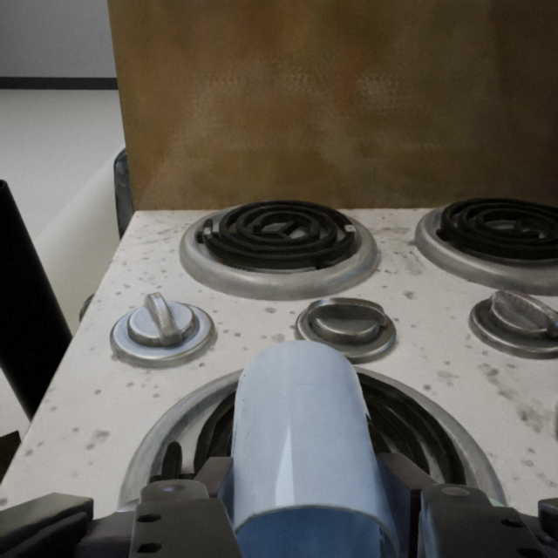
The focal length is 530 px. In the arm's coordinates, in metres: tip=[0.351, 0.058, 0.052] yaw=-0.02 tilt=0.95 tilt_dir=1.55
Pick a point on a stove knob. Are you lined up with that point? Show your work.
Stove knob: pixel (159, 318)
Going straight down, the gripper lands at: (301, 544)
Offset right in the picture ≈ -0.065 m
Offset up in the picture ≈ 0.127 m
Picture right, in the arm's axes = (cos(yaw), sin(yaw)) = (cos(-0.02), sin(-0.02)) = (1.000, -0.020)
Picture up, in the arm's axes = (-sin(yaw), cos(yaw)) = (0.020, 1.000)
Move = offset right * picture right + offset up * picture up = -0.065 * (1.000, -0.020) + 0.127 * (0.020, 1.000) = (-0.062, 0.128) m
New position = tip + move = (0.351, 0.058) + (-0.062, 0.128) = (0.289, 0.186) m
Length of the move = sqrt((-0.062)^2 + 0.128^2) = 0.142 m
Lined up (within 0.02 m)? 0.142 >= 0.02, so no
